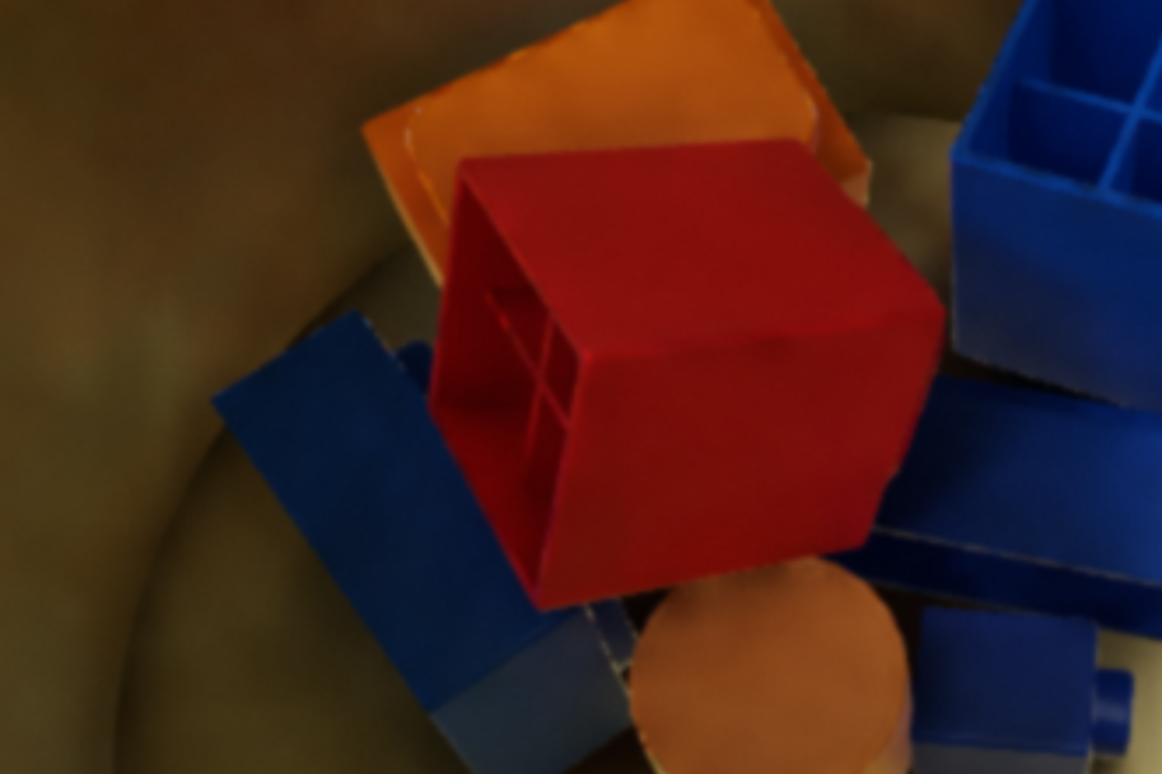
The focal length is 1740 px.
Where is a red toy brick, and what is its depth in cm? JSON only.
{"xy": [684, 376], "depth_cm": 15.5}
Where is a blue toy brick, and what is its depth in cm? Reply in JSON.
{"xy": [1132, 225], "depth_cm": 18.0}
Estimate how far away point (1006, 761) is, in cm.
18.5
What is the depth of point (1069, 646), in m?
0.18
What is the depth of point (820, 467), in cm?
17.3
